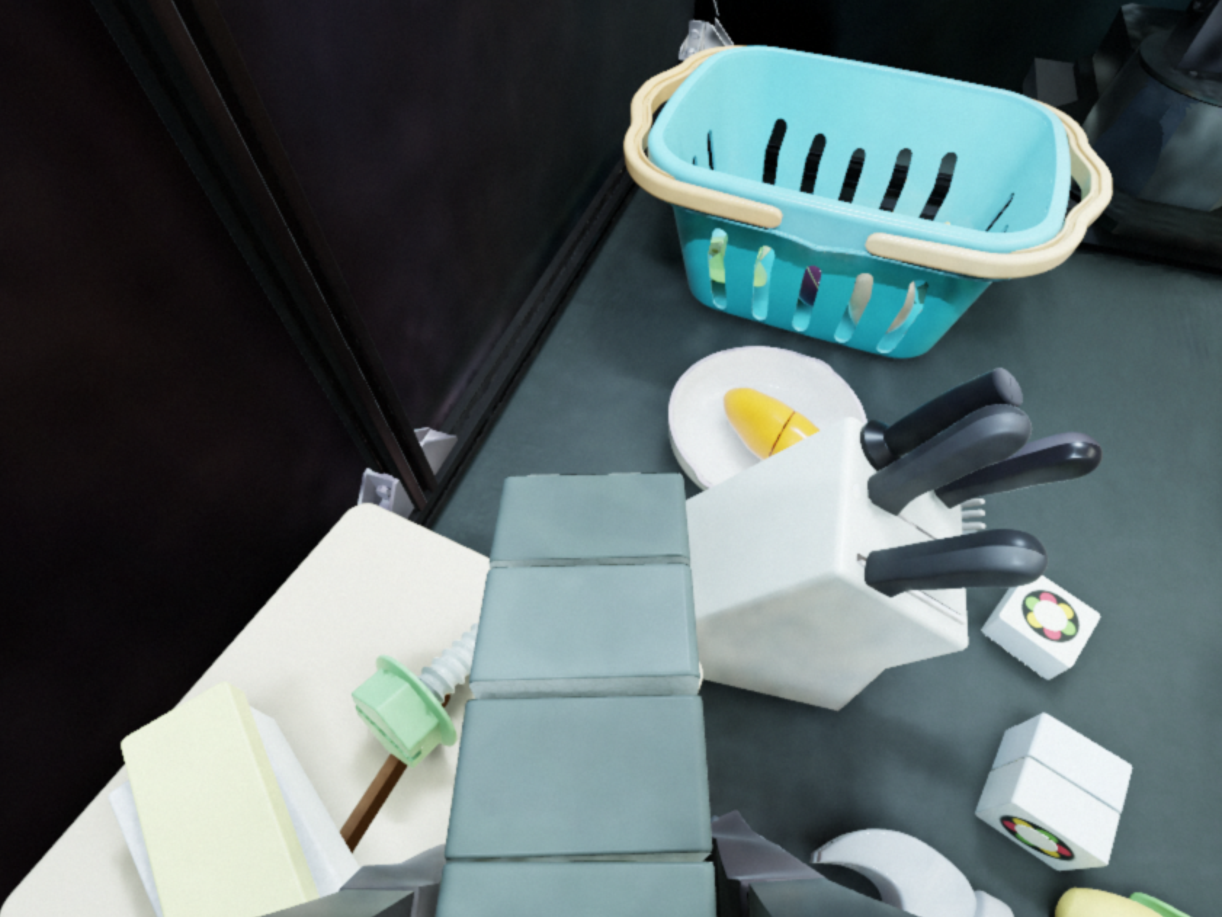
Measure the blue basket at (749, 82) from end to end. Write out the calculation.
Real size ~ 24.9 cm
Edge pixels: (625, 159), (1074, 249)
Size in pixels = sqrt((1074 - 625)**2 + (249 - 159)**2) = 458 px
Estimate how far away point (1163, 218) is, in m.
0.481
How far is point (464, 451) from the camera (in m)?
0.383
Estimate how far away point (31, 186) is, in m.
0.162
